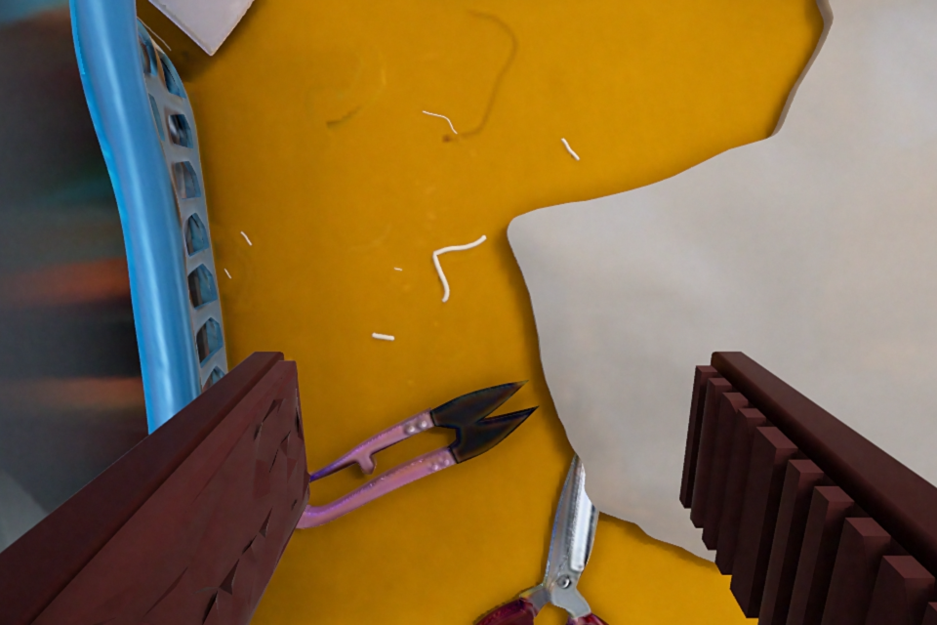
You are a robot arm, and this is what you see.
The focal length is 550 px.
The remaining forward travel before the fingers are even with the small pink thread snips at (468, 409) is 0.135 m.
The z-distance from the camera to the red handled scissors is 0.228 m.
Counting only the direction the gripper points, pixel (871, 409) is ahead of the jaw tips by 0.133 m.
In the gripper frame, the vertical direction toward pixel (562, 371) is down.
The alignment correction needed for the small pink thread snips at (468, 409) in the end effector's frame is 0.007 m left and 0.065 m down.
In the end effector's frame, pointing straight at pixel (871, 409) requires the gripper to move down.
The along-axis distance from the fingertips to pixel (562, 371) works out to 0.137 m.
